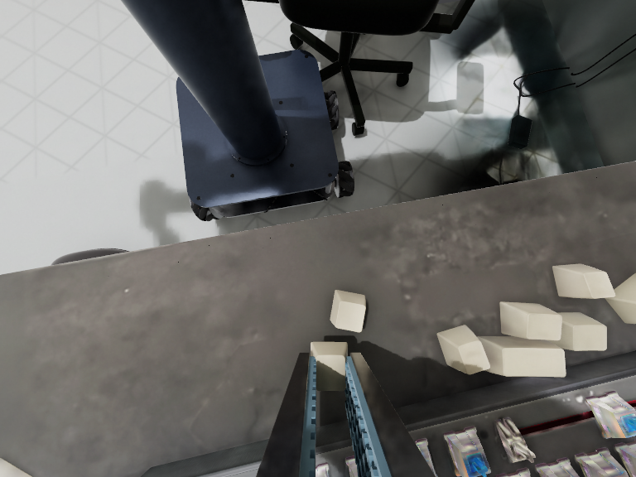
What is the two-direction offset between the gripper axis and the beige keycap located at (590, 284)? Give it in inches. 5.7 to the right and 1.6 up
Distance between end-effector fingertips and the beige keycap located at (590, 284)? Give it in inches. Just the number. 5.9
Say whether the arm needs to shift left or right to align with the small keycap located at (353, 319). right
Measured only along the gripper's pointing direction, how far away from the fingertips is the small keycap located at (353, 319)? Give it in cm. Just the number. 1.7
